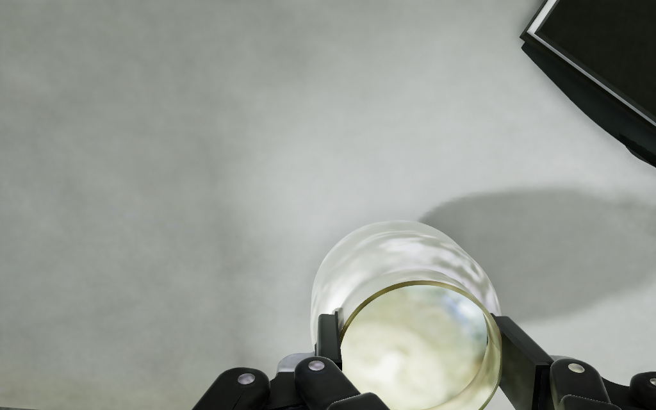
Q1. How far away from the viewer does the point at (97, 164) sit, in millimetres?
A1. 227 millimetres.

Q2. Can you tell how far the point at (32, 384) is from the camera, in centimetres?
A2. 24.7 centimetres.

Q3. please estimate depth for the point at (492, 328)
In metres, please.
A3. 0.148 metres.

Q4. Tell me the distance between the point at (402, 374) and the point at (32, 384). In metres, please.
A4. 0.223 metres.

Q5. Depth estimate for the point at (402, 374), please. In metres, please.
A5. 0.164 metres.

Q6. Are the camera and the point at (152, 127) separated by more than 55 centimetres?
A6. No.

